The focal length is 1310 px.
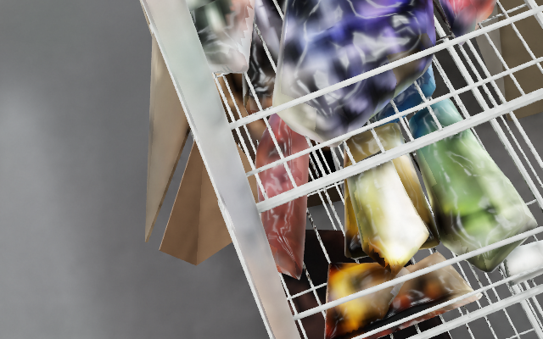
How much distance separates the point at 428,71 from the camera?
1.207m

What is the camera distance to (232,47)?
0.934 meters

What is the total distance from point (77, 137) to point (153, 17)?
3.651ft

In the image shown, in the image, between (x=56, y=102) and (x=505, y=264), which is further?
(x=56, y=102)

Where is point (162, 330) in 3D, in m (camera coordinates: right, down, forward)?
(-0.133, 0.198, 1.608)

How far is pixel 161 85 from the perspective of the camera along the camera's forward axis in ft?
5.049

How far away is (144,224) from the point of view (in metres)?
1.700

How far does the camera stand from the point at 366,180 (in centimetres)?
110.8

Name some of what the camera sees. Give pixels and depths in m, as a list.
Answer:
- white wire rack [180, 23]: 0.710 m
- snack packet [395, 226]: 1.080 m

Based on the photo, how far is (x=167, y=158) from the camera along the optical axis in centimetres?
148.6

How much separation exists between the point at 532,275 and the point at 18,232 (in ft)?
2.757

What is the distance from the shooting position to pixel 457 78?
1.728 meters

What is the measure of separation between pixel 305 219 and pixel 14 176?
2.423 feet

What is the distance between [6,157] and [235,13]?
0.920 meters

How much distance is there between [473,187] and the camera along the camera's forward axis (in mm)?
1117

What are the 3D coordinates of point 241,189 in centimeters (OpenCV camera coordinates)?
(-1.9, 1.3, 84.2)

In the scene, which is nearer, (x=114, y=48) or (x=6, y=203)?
(x=6, y=203)

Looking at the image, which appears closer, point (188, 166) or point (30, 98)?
point (188, 166)
